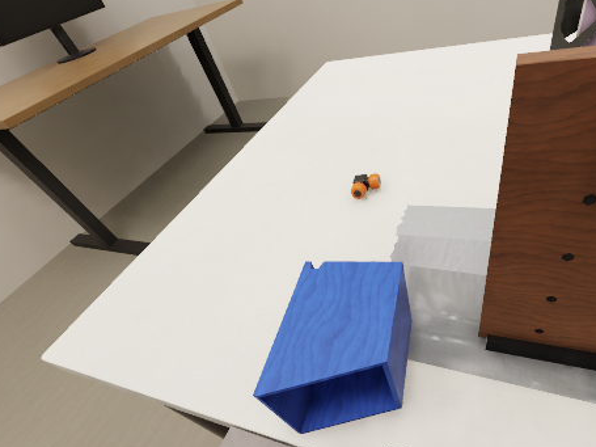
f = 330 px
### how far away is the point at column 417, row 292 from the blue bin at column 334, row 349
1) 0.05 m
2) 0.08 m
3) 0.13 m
3) 0.13 m

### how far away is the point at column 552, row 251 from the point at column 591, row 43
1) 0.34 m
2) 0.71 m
1) 0.34 m

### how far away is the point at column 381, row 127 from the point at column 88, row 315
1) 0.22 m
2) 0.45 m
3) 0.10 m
2) 0.45 m

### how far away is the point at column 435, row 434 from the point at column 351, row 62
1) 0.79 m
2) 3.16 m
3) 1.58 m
1) 0.79 m

